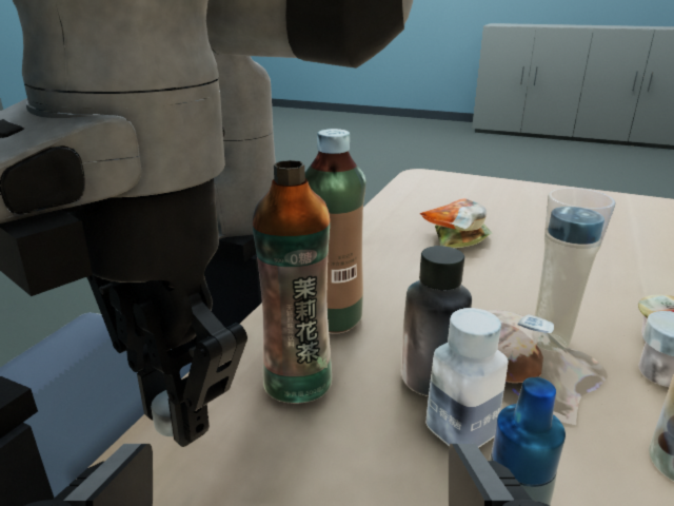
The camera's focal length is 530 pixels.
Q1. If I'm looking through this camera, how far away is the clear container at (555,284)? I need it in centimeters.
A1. 52.5

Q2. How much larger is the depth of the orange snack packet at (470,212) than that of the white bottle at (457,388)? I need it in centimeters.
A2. 35.8

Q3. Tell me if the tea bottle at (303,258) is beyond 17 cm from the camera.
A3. Yep.

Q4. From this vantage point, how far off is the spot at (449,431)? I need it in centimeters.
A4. 43.4

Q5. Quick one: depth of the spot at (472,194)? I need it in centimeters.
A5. 100.2

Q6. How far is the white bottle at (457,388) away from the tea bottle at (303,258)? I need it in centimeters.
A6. 15.6

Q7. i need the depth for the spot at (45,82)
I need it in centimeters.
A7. 22.2

